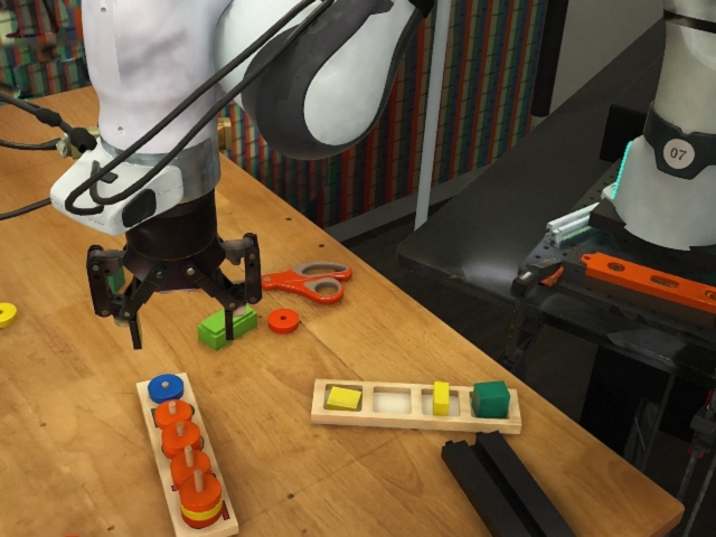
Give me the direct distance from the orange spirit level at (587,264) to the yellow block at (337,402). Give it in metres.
0.335 metres
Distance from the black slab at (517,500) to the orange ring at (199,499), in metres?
0.290 metres
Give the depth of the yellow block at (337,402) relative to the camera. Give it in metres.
0.909 metres
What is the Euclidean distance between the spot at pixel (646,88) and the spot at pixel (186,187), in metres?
0.886 metres
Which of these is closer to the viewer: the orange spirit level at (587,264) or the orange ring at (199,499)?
the orange ring
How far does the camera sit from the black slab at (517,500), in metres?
0.817 metres
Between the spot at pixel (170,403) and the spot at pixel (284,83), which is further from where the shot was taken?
the spot at pixel (170,403)
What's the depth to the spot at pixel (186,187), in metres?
0.655 metres
